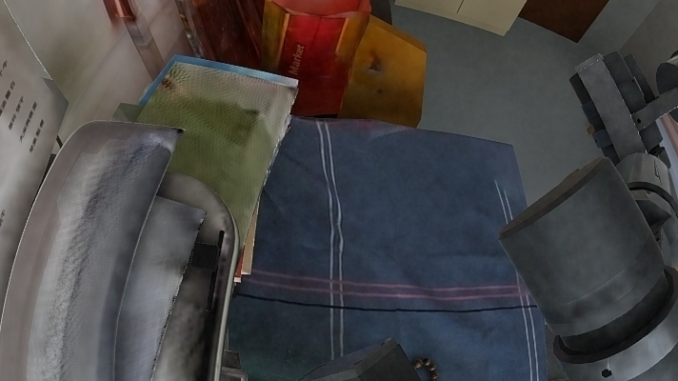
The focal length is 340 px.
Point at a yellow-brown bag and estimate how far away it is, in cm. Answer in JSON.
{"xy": [395, 55], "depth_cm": 69.7}
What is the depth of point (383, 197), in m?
0.52
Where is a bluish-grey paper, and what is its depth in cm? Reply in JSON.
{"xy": [135, 321], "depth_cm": 16.2}
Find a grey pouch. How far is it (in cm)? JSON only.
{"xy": [107, 225], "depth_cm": 16.1}
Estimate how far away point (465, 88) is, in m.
1.79
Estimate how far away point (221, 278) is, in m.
0.19
